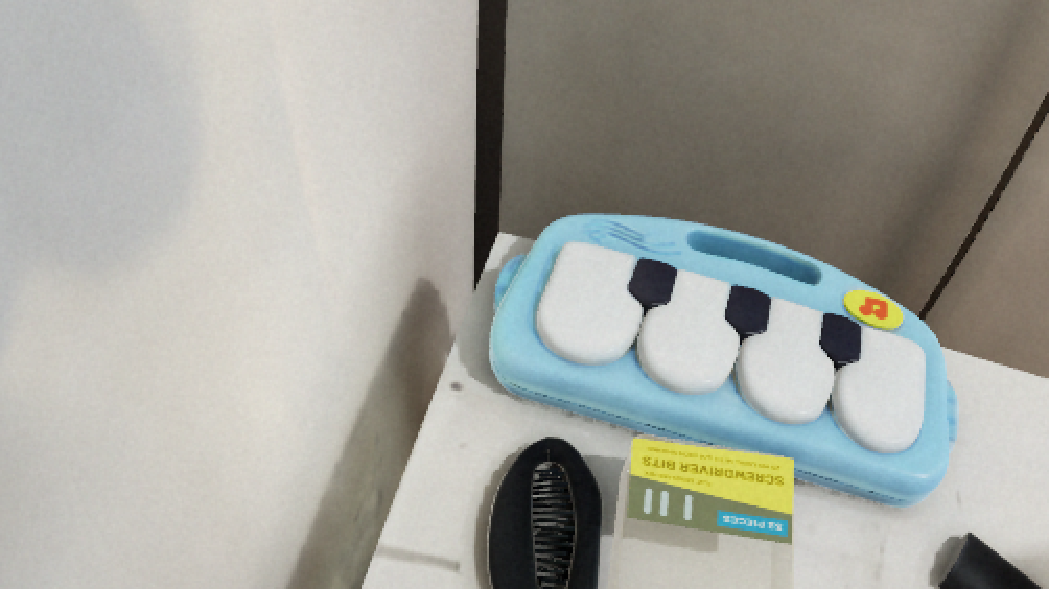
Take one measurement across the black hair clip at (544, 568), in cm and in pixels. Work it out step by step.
Actual size ≈ 5.3 cm
Endpoints: (487, 568), (599, 568)
Apparent size = 599 − 487 = 112 px
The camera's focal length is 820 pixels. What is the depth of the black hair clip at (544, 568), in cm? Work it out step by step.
Depth = focal length × actual size ÷ apparent size = 820 × 5.3 ÷ 112 = 38.8 cm
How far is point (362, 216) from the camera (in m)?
0.44
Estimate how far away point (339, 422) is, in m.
0.50
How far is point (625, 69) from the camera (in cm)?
56.3
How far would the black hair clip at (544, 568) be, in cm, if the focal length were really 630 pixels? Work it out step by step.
Depth = focal length × actual size ÷ apparent size = 630 × 5.3 ÷ 112 = 29.8 cm
